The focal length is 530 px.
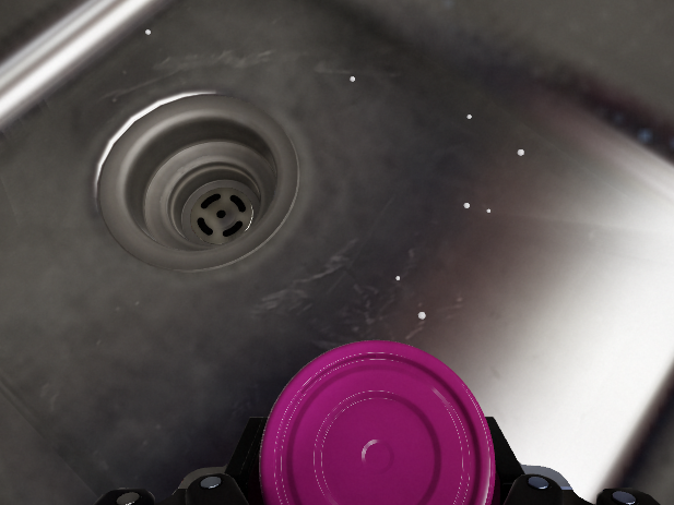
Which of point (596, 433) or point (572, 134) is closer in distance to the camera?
point (596, 433)

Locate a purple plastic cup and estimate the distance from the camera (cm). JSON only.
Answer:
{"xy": [365, 443], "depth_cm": 13.0}

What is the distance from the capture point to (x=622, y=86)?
10.71 inches

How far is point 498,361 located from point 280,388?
0.346ft

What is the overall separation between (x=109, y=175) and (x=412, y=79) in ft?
0.60

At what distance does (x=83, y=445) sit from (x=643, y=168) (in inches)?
12.32

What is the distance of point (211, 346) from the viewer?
0.26 metres

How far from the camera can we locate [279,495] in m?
0.12

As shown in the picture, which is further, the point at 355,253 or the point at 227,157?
the point at 227,157

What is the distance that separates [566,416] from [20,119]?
331 mm

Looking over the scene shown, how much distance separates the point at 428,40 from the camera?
31.6 centimetres

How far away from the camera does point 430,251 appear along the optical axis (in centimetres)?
27.4

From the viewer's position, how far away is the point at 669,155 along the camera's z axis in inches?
10.77

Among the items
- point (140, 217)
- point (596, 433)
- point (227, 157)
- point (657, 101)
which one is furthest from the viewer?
point (227, 157)

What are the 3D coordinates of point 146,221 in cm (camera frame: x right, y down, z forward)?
(-11.4, -1.9, 32.2)

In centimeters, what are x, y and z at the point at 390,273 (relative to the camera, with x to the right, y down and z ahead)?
(2.8, 1.1, 27.1)

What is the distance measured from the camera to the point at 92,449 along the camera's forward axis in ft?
0.80

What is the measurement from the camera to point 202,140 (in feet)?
1.10
